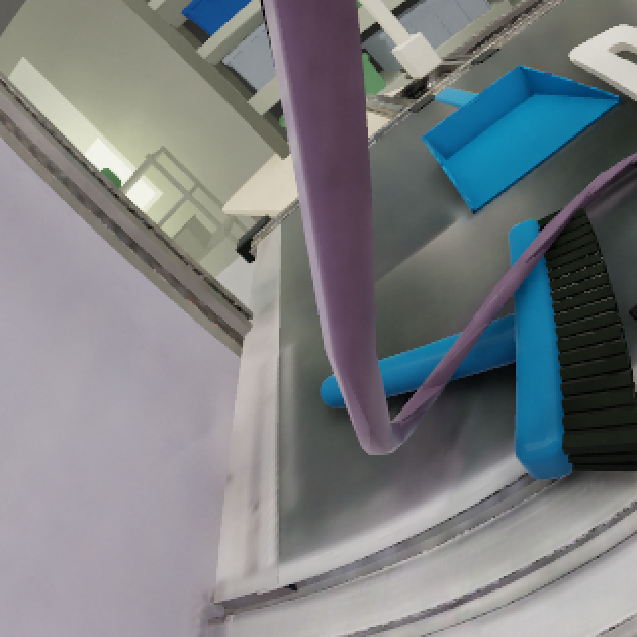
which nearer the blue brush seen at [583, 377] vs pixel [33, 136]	blue brush seen at [583, 377]
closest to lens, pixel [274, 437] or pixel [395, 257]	pixel [274, 437]
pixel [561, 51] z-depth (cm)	28.9
